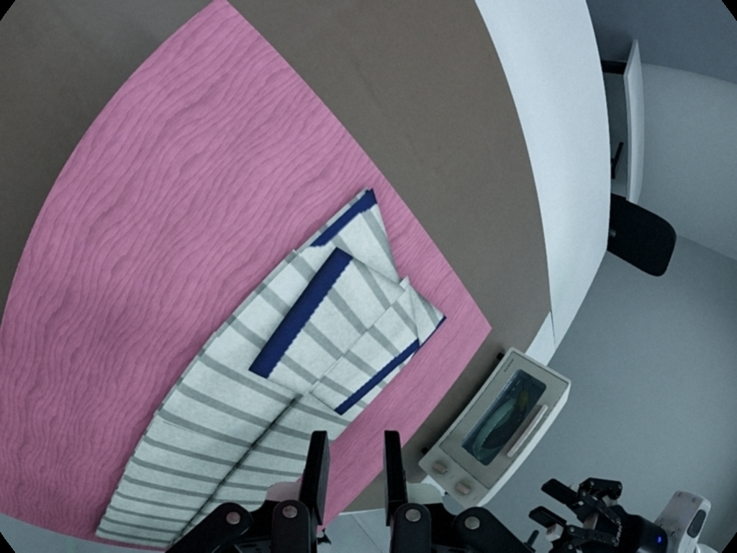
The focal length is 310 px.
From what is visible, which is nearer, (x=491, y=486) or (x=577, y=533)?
(x=577, y=533)

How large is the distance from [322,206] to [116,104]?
0.431 ft

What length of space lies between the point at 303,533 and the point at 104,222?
157mm

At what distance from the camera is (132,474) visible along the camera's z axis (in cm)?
14.7

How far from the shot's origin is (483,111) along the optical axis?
0.371 meters

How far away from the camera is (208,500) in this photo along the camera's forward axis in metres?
0.199

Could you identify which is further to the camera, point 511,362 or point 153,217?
point 511,362

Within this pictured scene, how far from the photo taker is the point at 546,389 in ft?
1.851

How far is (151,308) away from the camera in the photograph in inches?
5.52

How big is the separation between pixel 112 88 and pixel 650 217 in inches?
70.59

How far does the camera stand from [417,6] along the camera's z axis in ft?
0.829

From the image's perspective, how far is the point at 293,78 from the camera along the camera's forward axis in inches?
5.56

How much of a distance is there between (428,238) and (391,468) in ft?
0.613

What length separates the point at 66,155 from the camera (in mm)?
138

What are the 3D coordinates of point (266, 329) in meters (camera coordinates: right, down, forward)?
(-0.062, 0.032, 0.180)

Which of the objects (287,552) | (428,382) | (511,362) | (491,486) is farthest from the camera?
(511,362)

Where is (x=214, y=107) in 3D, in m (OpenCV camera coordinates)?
(-0.077, -0.084, 0.125)
